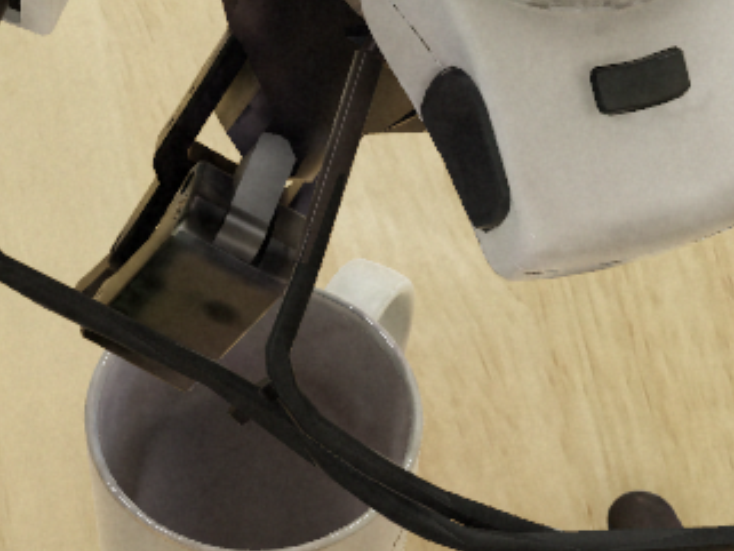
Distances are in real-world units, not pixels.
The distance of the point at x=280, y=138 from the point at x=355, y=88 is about 0.06 meters.
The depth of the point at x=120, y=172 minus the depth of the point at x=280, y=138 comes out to 0.43 meters.
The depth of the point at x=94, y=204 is 1.65 meters.
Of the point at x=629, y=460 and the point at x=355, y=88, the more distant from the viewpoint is the point at x=629, y=460.
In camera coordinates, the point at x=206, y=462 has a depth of 1.53 meters.
